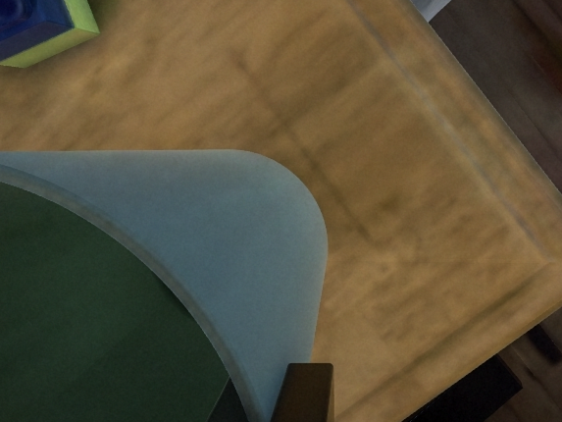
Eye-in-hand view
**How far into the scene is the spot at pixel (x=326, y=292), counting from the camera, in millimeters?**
About 278 mm.

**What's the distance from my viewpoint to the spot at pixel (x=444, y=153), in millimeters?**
Its depth is about 263 mm.

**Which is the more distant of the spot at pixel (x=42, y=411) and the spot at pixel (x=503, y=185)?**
My answer is the spot at pixel (x=503, y=185).

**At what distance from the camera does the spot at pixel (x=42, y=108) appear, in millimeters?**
293 mm or so.

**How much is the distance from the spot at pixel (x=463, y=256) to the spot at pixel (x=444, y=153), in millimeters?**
Looks like 36 mm.

